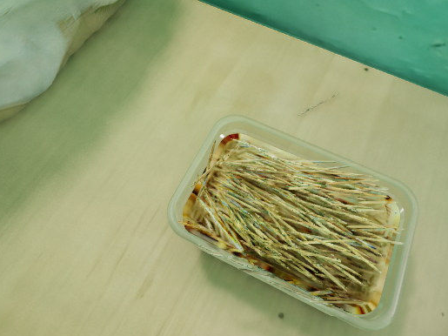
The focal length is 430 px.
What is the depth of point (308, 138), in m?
0.455
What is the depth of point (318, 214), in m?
0.324
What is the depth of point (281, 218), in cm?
31.2
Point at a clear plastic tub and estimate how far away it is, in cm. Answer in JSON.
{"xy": [175, 211], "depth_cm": 33.5}
